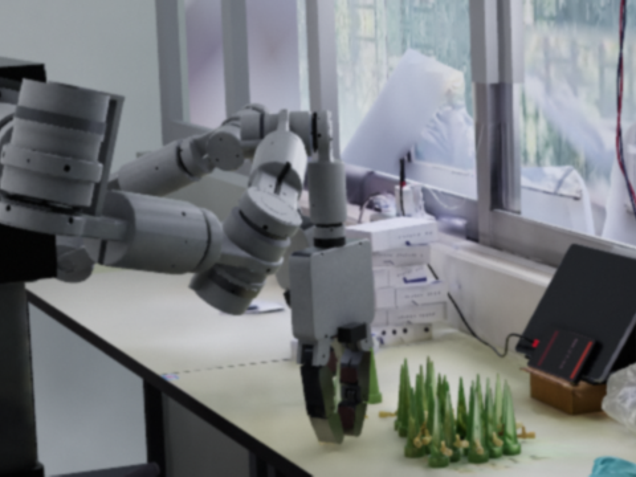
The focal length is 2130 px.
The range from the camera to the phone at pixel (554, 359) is 3.3 m.
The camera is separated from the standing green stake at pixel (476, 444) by 3.0 m.
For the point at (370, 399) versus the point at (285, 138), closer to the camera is the point at (285, 138).
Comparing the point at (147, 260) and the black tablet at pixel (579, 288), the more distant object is the black tablet at pixel (579, 288).
